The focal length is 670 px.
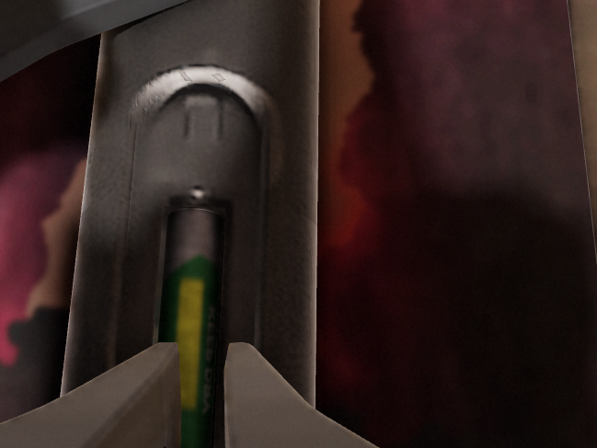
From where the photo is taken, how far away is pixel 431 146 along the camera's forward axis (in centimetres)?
14.6

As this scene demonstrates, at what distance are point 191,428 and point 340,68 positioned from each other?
84 mm

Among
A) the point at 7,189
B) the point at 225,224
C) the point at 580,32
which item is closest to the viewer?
the point at 225,224

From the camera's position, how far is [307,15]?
0.435 feet

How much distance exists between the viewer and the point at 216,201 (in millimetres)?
117

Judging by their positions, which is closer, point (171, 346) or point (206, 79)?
point (171, 346)

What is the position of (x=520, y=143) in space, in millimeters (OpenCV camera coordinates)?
(47, -17, 147)

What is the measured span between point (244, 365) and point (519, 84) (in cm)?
10.6

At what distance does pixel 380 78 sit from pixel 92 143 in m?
0.065

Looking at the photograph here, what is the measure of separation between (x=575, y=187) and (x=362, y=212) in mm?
45

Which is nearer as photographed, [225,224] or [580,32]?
[225,224]

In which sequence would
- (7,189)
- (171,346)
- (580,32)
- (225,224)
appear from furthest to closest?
1. (580,32)
2. (7,189)
3. (225,224)
4. (171,346)

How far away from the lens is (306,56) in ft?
0.426

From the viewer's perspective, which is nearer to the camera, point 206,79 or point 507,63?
point 206,79

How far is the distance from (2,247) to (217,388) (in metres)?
0.058

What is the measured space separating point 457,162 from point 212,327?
0.216ft

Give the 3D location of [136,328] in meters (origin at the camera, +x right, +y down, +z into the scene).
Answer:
(-0.027, 0.018, 0.110)

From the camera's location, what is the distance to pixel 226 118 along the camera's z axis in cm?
12.2

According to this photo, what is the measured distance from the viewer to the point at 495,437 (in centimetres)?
13.0

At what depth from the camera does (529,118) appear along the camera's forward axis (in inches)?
5.87

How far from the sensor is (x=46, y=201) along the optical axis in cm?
13.6

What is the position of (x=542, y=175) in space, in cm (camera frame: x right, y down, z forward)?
(5.1, -1.0, 14.6)

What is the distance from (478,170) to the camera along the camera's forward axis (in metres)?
0.145
